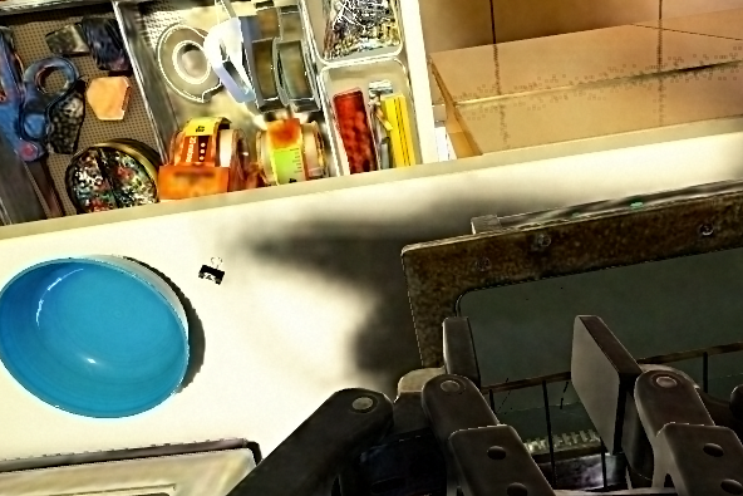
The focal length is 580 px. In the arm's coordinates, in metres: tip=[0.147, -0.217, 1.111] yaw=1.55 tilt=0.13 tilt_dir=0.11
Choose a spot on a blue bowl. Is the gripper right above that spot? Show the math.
Blue bowl: at (107, 308)
Where the gripper would land: (413, 43)
Error right in the image: about -0.235 m
Error up in the image: about -0.103 m
Image right, in the arm's axes = (cos(yaw), sin(yaw)) = (cos(1.55), sin(1.55)) = (0.021, 1.000)
Image up, in the arm's axes = (-sin(yaw), cos(yaw)) = (-1.000, 0.021)
Move = error right * image right + error up * image up = -0.235 * (0.021, 1.000) + (-0.103) * (-1.000, 0.021) = (0.098, -0.237) m
New position = tip + move = (0.147, -0.217) + (0.098, -0.237) = (0.245, -0.454) m
Distance to move = sqrt(0.098^2 + (-0.237)^2) = 0.256 m
Lined up (within 0.02 m)? 0.256 >= 0.02, so no
